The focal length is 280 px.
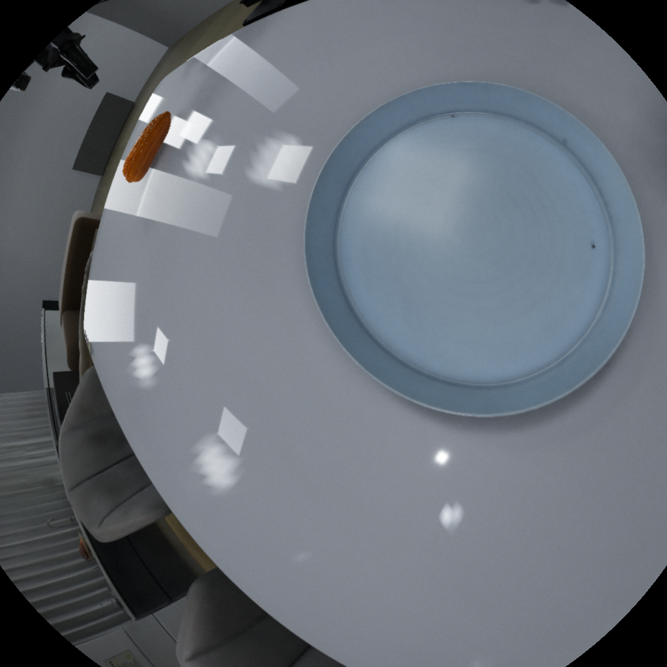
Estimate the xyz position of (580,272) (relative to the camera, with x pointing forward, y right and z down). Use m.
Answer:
(0.095, 0.119, -0.029)

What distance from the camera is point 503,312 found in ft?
0.384

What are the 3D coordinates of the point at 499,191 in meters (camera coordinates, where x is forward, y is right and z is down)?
(0.114, 0.085, -0.073)

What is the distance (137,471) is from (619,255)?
803mm

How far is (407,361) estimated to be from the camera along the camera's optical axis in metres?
0.142

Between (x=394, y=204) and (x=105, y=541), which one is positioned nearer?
(x=394, y=204)

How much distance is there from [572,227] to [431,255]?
0.079 m

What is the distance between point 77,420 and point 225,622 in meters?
0.588

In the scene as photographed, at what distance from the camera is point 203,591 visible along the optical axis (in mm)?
320

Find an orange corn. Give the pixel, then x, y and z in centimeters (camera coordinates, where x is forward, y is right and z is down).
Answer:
(158, 125), at (29.1, -27.4, -32.6)

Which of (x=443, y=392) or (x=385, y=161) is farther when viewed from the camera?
(x=385, y=161)

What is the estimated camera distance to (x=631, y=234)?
69mm

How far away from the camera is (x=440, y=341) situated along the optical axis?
5.25 inches

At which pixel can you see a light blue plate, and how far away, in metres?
(486,274), 0.121 metres

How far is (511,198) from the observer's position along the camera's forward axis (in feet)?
0.364

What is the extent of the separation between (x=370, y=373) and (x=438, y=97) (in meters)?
0.163

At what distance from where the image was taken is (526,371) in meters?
0.111

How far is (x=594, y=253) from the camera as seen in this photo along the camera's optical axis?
0.090 metres
